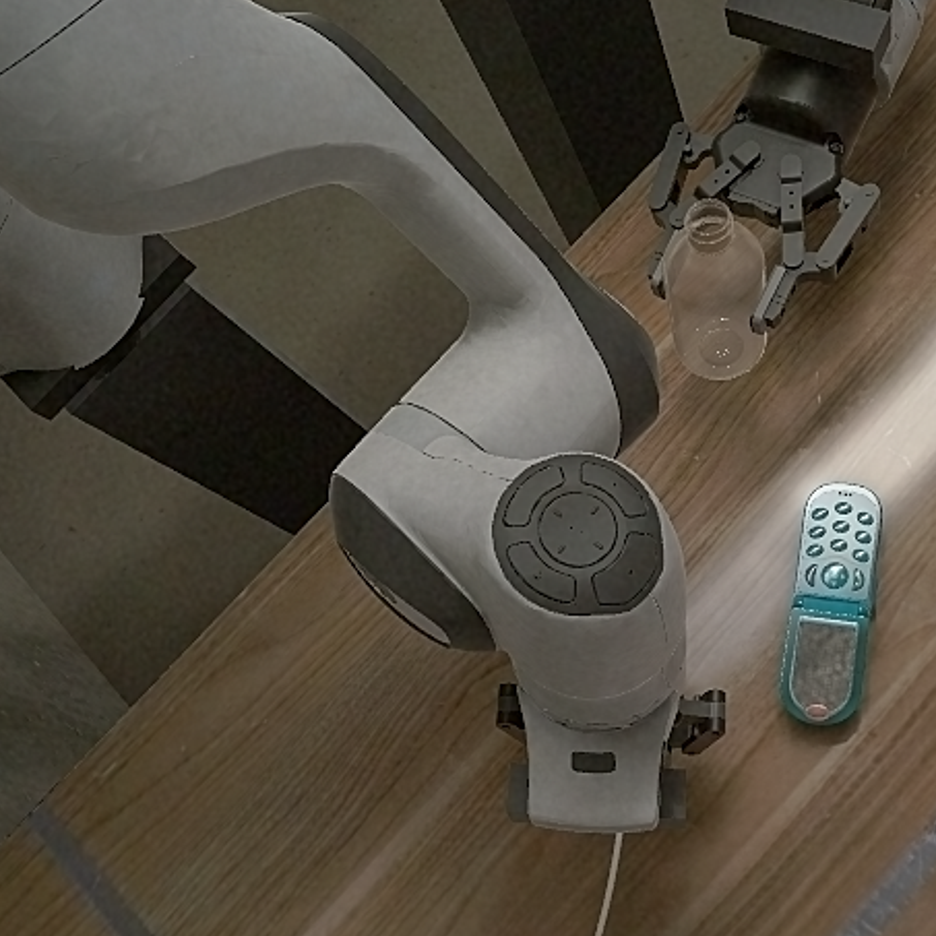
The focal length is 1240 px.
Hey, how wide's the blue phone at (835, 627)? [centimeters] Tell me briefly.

About 4.8 centimeters across.

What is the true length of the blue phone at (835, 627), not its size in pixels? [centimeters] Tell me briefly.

around 16.0 centimeters

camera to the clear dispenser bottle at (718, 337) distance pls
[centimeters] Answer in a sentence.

It's roughly 73.8 centimeters from the lens.

